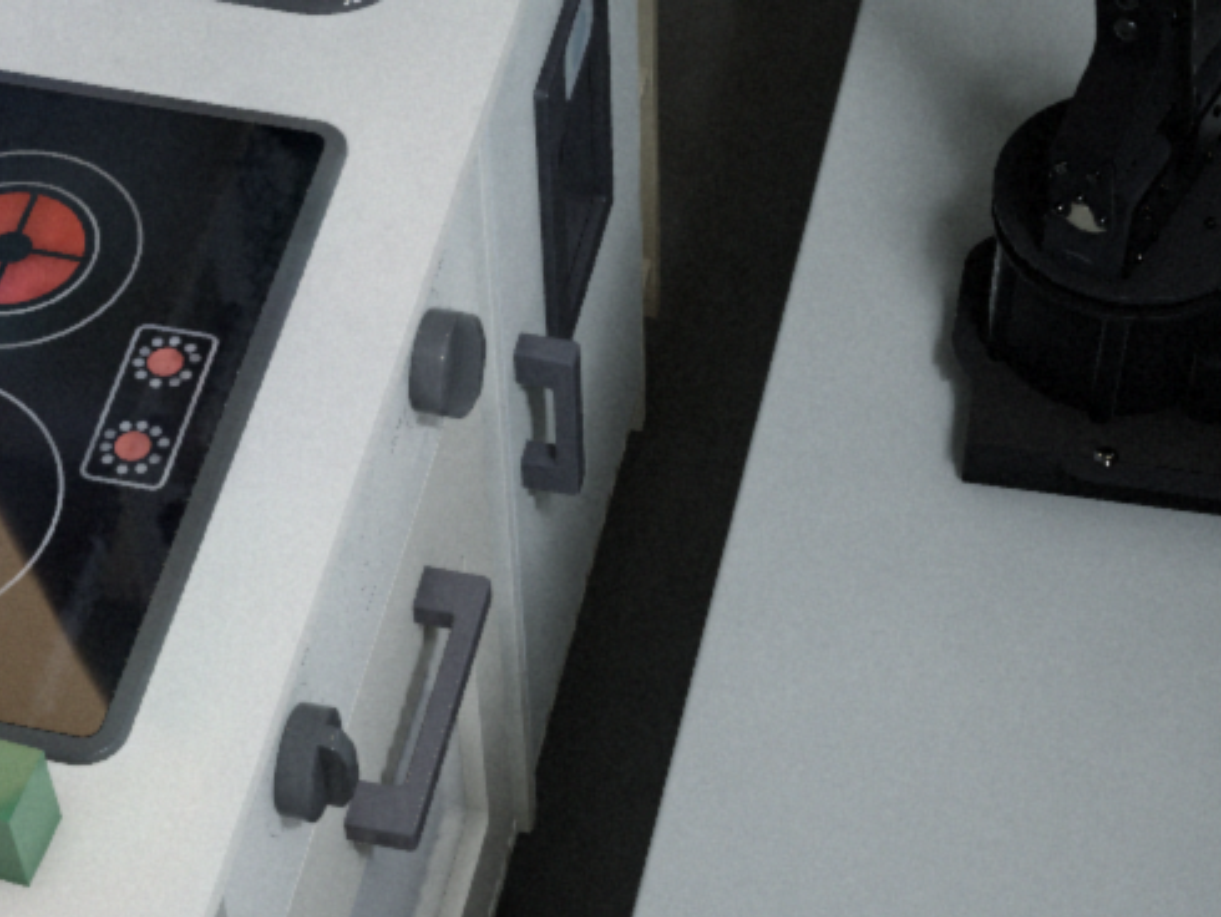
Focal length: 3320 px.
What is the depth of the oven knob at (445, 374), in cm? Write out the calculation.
True size: about 3.8 cm
Opposite edges: (439, 415), (456, 311)
Size in pixels = sqrt((456 - 439)^2 + (415 - 311)^2) = 105 px
Depth = focal length * true size / size in pixels = 3320 * 3.8 / 105 = 120.2 cm
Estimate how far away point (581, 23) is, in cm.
137.8
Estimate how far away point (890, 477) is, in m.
1.236
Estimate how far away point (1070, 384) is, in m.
1.213
